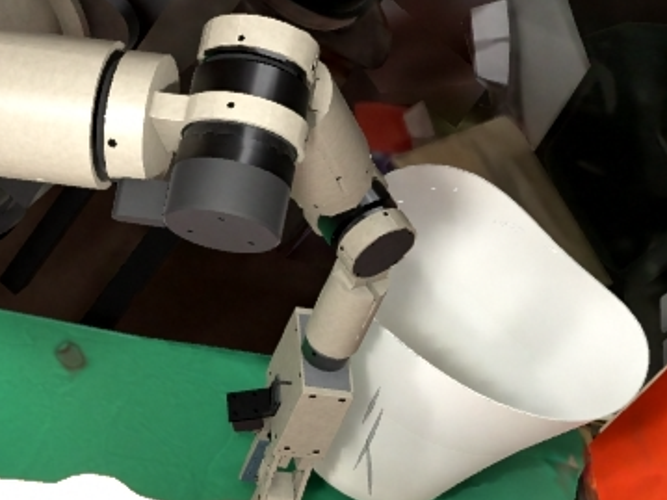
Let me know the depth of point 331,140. 209 centimeters.
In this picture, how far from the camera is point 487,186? 261 centimeters.
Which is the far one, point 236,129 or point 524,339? Point 524,339.
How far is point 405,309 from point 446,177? 14 centimeters.
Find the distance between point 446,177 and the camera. 259 centimeters.
